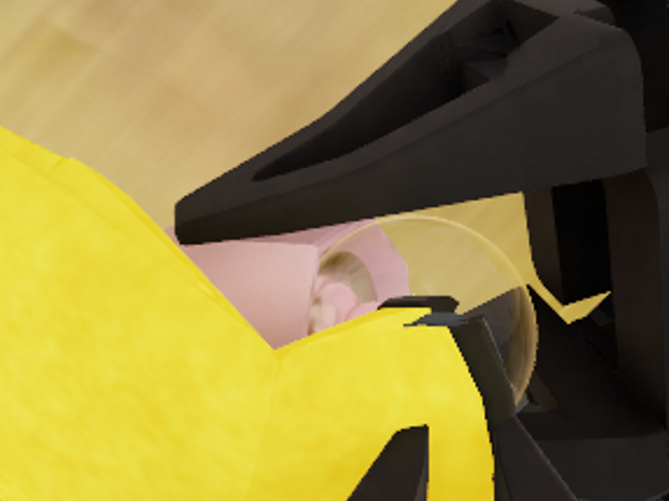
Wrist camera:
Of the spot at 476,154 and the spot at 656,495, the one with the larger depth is the spot at 656,495.
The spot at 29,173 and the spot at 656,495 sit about 0.12m from each other.
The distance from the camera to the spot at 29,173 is 0.11m.
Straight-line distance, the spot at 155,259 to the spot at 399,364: 0.03m.
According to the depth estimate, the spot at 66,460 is 0.11m from the camera.
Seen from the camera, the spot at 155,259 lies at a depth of 0.11m.
